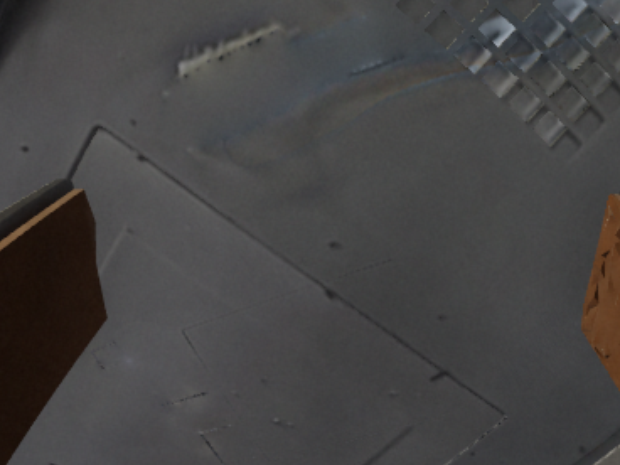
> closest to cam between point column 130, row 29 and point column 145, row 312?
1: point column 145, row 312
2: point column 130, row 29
2
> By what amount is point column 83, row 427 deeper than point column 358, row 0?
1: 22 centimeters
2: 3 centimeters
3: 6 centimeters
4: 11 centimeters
3
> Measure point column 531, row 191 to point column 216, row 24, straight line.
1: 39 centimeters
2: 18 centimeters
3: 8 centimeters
3
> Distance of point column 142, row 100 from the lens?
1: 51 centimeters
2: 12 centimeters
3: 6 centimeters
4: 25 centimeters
2
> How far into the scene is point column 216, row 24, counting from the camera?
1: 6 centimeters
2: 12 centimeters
2
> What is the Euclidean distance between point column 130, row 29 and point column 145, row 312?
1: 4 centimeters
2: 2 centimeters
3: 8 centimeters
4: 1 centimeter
3
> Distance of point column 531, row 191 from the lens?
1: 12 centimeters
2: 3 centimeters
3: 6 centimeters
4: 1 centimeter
1
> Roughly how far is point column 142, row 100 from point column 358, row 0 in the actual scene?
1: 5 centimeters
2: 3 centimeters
1
